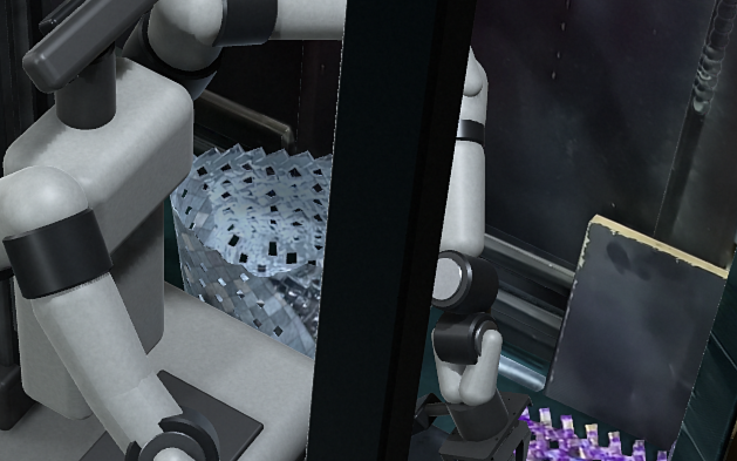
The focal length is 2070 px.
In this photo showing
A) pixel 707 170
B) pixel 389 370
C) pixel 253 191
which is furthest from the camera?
pixel 253 191

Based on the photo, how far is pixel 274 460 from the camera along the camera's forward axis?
2458mm

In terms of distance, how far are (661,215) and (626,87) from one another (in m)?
0.182

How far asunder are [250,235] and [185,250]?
0.190m

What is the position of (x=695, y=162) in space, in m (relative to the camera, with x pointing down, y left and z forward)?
(-0.081, -0.387, 2.433)

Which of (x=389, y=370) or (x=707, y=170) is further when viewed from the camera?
(x=707, y=170)

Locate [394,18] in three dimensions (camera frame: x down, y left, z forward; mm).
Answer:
(-83, -10, 809)

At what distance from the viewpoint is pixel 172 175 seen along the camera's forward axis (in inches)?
84.74

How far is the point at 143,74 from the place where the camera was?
6.973ft

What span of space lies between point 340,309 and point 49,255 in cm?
99.3

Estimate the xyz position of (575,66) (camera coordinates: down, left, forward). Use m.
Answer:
(-0.195, -0.246, 2.451)

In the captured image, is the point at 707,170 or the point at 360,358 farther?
the point at 707,170

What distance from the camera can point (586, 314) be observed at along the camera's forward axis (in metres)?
2.660

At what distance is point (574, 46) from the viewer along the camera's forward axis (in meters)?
2.431

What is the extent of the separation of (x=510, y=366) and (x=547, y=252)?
0.198 m

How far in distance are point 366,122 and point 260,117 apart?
1.952 meters

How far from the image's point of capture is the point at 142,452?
6.359ft

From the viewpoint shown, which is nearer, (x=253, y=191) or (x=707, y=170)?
(x=707, y=170)

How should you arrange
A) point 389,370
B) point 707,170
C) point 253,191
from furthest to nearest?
point 253,191
point 707,170
point 389,370

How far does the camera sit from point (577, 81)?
8.090ft

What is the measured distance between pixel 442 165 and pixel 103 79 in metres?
1.190

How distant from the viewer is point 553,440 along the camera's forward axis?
2733 millimetres

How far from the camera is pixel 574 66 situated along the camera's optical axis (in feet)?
8.044
